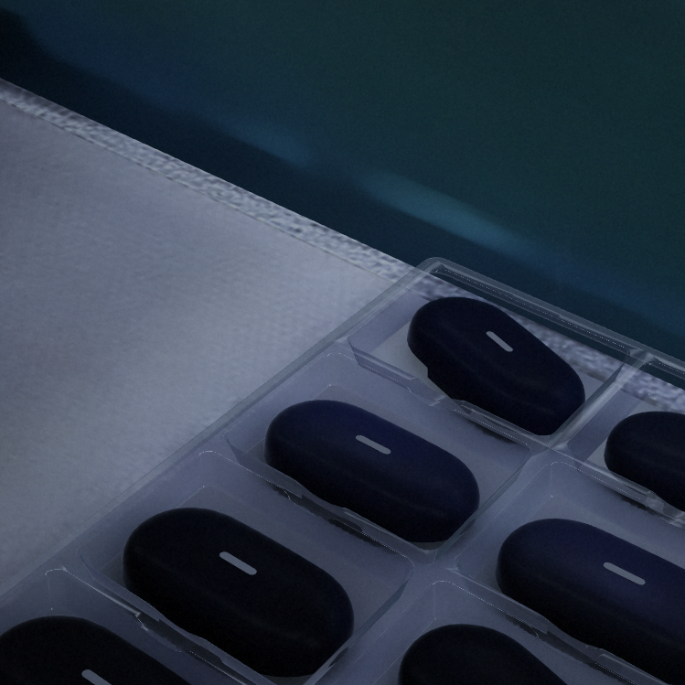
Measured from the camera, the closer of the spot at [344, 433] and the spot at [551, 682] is the spot at [551, 682].
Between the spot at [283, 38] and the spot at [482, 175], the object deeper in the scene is the spot at [283, 38].
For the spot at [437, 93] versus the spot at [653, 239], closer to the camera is the spot at [653, 239].
